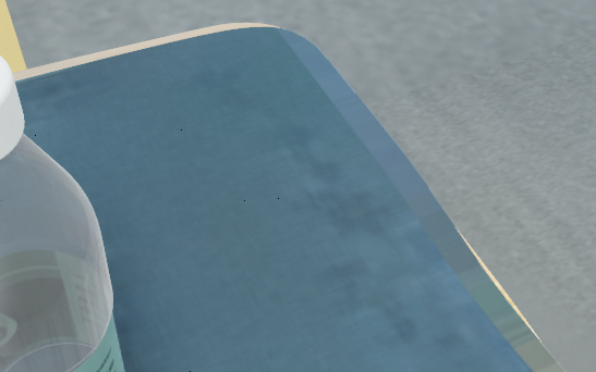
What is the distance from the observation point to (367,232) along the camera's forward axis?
470 millimetres

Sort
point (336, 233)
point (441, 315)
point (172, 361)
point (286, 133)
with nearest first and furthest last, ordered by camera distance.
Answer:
point (172, 361) → point (441, 315) → point (336, 233) → point (286, 133)

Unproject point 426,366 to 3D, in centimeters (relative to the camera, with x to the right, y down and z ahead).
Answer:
(6.3, 8.9, 41.6)

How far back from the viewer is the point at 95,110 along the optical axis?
1.703 feet

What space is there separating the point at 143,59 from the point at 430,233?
0.733 feet

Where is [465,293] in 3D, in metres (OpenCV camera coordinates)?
(0.088, 0.056, 0.447)

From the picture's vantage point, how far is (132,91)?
0.532m

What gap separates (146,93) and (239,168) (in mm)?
87

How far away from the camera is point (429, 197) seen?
0.490 m

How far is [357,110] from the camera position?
53.4cm

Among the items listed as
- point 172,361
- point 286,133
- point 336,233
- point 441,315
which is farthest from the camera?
point 286,133

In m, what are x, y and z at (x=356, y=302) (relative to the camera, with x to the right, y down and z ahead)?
(0.030, 0.061, 0.438)

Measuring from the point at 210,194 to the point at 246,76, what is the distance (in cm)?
10.4

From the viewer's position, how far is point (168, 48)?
56.3 centimetres

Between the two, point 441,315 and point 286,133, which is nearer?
point 441,315

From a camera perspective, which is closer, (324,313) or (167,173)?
(324,313)

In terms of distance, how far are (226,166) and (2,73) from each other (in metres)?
0.287

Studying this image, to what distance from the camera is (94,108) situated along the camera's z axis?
0.520 meters

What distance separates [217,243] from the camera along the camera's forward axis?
0.457m

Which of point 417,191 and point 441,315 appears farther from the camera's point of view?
point 417,191

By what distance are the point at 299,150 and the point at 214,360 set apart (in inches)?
5.94

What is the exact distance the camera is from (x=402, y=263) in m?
0.457

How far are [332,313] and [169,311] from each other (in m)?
0.084
